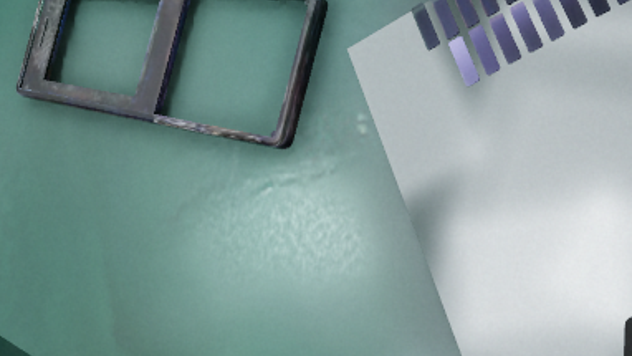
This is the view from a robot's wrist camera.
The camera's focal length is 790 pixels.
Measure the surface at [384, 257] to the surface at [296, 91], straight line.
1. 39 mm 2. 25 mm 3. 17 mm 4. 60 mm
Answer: 4
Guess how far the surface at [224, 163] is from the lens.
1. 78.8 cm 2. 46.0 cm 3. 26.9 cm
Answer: 3
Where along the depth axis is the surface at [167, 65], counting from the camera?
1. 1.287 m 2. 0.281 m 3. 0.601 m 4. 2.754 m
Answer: 2
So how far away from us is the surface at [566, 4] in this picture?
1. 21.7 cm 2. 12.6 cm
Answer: 1
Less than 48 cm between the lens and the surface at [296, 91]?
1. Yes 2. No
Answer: 1
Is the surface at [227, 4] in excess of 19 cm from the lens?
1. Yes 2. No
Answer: 1
